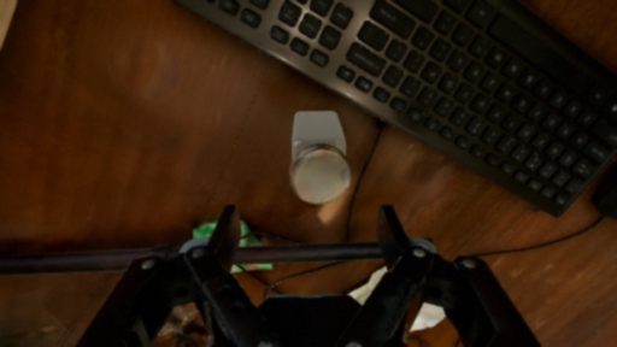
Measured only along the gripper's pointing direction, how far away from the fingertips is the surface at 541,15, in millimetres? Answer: ~152 mm
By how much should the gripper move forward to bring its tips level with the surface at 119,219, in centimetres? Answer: ~14.9 cm
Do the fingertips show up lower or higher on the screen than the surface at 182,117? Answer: lower
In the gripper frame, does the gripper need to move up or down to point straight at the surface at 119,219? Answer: down
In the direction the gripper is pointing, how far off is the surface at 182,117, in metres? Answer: ~0.150 m
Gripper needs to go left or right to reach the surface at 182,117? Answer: left
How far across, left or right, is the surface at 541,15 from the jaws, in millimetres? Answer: 205 mm right
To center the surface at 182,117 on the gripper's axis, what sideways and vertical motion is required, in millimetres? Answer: 127 mm left, 12 mm up
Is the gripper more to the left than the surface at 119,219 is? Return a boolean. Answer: false
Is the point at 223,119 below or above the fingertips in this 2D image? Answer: above
